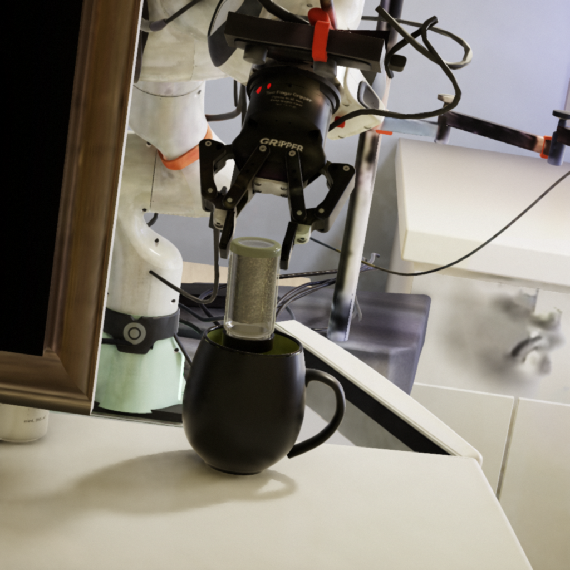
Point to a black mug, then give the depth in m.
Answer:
(246,409), 1.269 m

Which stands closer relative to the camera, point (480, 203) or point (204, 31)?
point (204, 31)

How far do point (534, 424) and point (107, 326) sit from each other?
3.548 ft

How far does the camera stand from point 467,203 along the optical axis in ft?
10.343

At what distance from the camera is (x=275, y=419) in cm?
127.8

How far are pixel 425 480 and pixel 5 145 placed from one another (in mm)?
622

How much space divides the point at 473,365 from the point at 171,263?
95.0 centimetres

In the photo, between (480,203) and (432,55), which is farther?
(480,203)

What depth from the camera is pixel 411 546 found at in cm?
121.2

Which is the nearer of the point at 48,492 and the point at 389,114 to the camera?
the point at 48,492

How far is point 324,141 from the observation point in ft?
4.378

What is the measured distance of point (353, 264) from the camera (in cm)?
241.5

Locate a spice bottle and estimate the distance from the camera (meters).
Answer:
(245, 287), 1.277 meters

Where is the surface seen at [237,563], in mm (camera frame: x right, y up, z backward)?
(-35, -206, -1134)

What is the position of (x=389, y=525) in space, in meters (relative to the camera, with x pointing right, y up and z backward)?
(0.086, -0.197, -1.248)

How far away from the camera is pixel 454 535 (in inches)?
49.10

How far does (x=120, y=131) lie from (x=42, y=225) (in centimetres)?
7.1

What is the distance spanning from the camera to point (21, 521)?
114.9 cm

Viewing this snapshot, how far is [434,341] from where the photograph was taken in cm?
290.8
